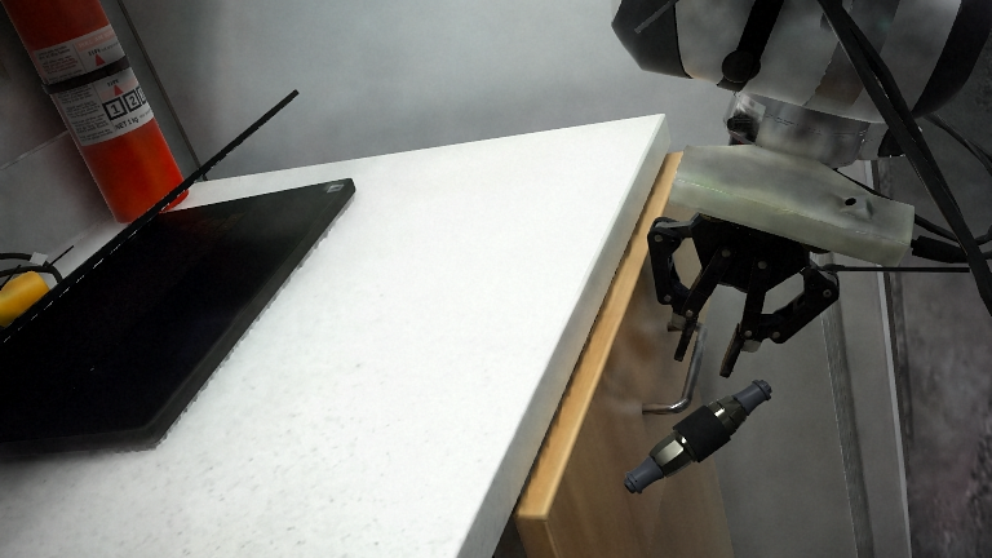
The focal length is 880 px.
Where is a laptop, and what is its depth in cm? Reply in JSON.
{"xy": [185, 319], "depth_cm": 64.4}
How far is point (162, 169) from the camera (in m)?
0.938
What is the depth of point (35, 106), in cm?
93.1
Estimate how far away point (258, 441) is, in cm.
50.5
